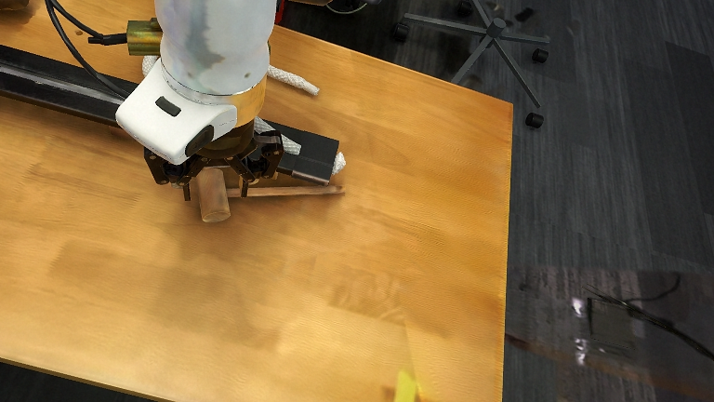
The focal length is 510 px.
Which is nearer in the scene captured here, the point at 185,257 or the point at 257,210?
the point at 185,257

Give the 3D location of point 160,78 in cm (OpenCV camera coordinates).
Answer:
(-16.1, -10.0, 42.0)

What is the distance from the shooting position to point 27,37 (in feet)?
2.38

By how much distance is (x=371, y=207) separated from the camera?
0.72m

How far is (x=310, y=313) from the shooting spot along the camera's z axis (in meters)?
0.62

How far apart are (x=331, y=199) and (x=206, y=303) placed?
217mm

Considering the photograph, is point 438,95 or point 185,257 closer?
point 185,257

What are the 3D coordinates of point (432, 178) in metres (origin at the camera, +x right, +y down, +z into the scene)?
(0.114, -0.034, 0.773)

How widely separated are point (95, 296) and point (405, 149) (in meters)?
0.46

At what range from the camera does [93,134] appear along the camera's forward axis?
2.213 feet

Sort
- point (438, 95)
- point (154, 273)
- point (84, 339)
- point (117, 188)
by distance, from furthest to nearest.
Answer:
point (438, 95) → point (117, 188) → point (154, 273) → point (84, 339)

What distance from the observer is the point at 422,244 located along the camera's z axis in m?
0.71

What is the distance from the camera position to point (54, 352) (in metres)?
0.54

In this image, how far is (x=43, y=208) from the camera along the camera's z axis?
0.61 m

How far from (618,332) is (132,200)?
1.49 m

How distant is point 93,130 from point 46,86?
0.251 feet

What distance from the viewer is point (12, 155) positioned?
633 mm

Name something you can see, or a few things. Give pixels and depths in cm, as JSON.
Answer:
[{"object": "wooden mallet", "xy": [207, 192], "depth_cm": 63.9}, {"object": "white rope", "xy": [278, 73], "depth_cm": 78.5}]
